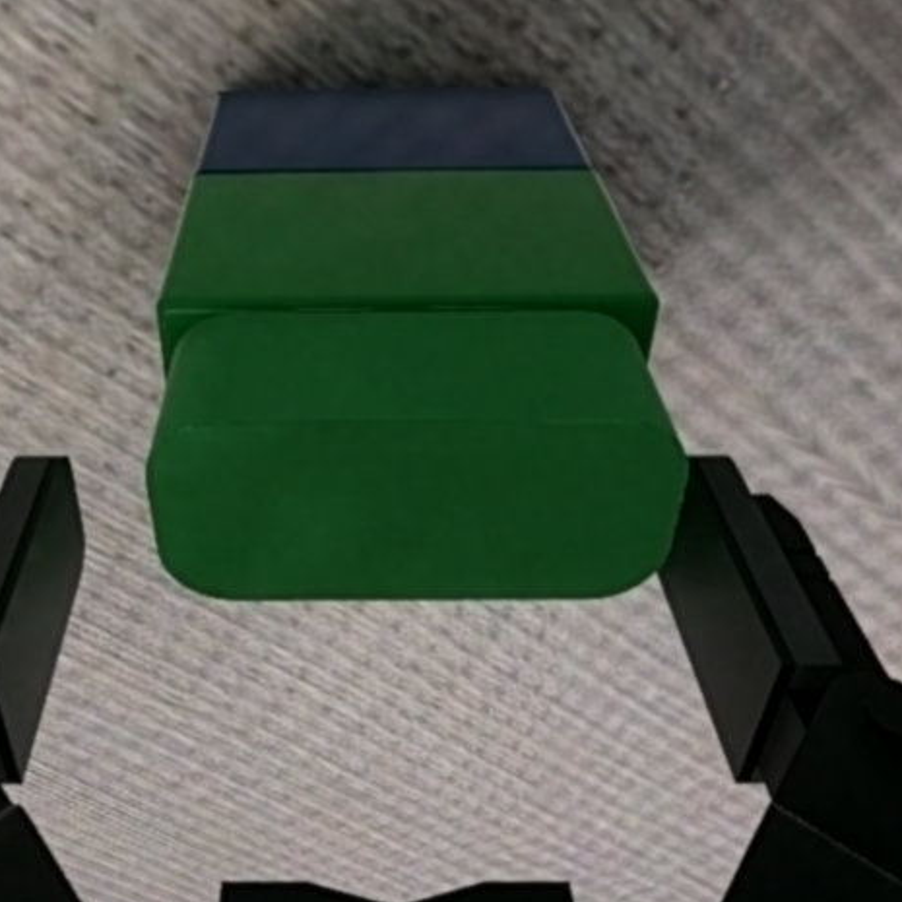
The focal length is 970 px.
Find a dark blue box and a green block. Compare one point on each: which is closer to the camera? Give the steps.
Dark blue box: pixel (431, 125), depth ≈ 16.5 cm
Green block: pixel (487, 431), depth ≈ 10.2 cm
Compare the depths: 10.2 < 16.5
Closer: green block
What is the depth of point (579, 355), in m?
0.111
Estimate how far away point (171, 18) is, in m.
0.174
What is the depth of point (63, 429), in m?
0.228
